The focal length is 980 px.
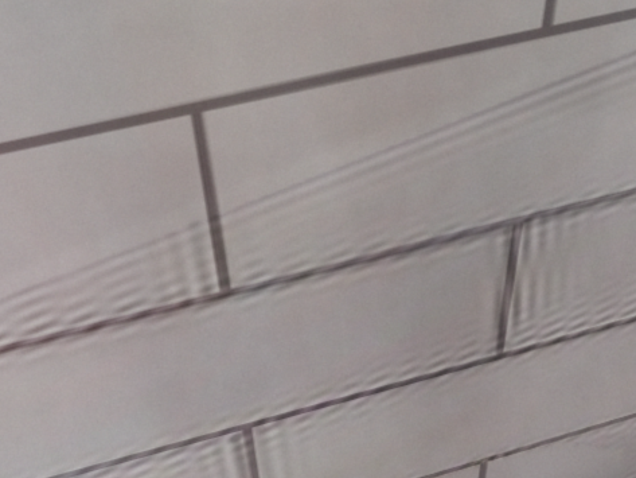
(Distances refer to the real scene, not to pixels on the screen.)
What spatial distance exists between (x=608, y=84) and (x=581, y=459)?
11.5 centimetres

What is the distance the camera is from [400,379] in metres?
0.186

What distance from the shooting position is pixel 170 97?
0.124 meters

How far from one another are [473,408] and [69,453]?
80mm

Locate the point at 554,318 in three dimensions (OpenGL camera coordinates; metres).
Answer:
(0.045, -0.015, -0.186)

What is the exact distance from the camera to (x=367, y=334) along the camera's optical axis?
0.173 m

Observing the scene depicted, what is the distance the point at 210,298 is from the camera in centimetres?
15.4

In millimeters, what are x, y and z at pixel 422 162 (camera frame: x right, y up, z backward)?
(16, 11, -146)

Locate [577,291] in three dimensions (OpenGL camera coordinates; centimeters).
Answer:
(4.8, -1.0, -18.2)

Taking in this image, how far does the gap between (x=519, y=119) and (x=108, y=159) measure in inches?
2.38

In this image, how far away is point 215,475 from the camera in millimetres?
191

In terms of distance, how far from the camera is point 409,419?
197 mm

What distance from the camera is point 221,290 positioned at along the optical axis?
0.503 ft

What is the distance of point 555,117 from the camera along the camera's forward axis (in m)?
0.147

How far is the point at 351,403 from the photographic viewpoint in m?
0.187
